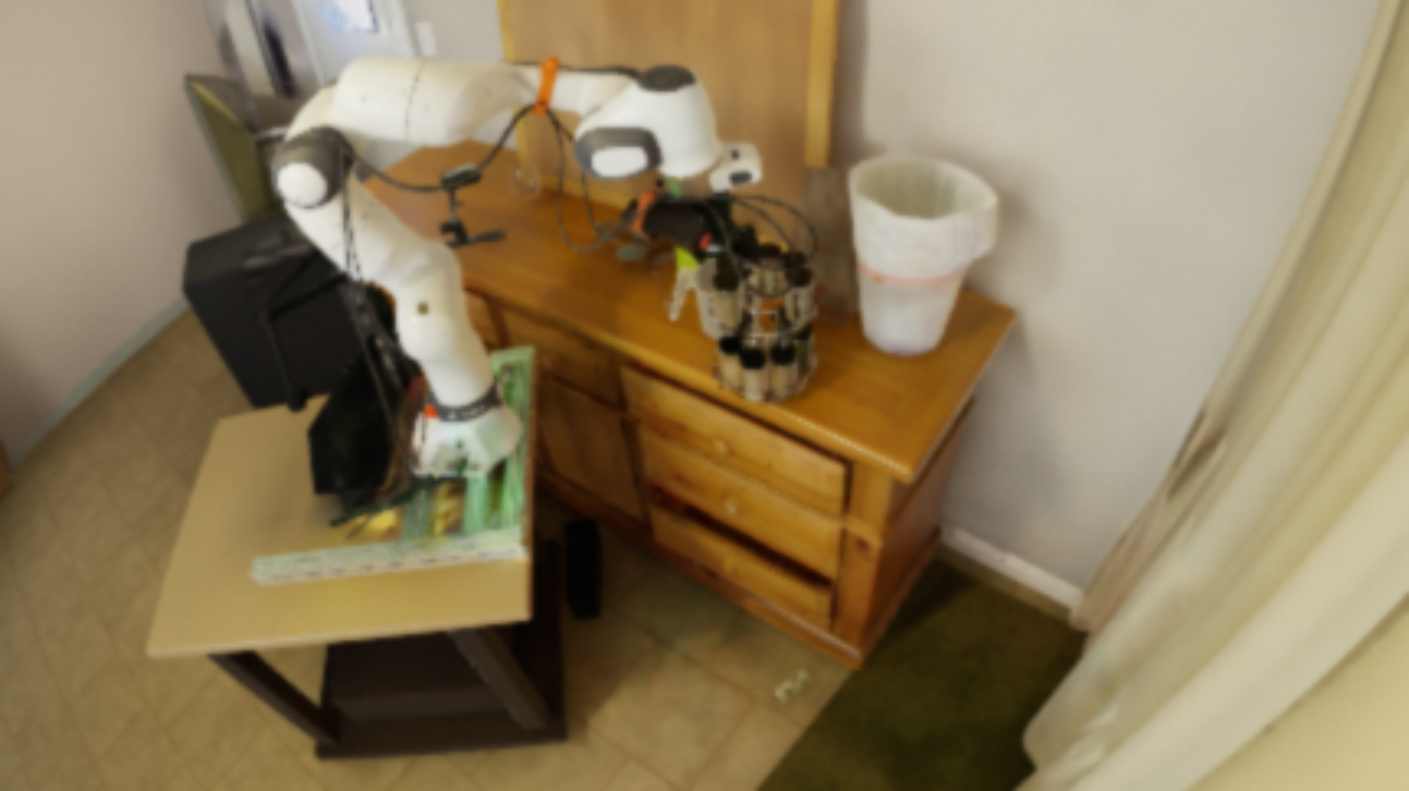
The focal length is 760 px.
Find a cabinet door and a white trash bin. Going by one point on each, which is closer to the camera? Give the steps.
Cabinet door: pixel (593, 439), depth ≈ 190.4 cm
White trash bin: pixel (910, 331), depth ≈ 131.0 cm
Compare the depths: 131.0 < 190.4
Answer: white trash bin
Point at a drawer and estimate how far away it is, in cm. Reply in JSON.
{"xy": [697, 420], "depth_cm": 150.8}
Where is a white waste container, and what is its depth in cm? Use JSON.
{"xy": [946, 207], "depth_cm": 127.1}
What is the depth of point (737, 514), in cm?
170.3
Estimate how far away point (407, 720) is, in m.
1.739
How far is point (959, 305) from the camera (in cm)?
145.9
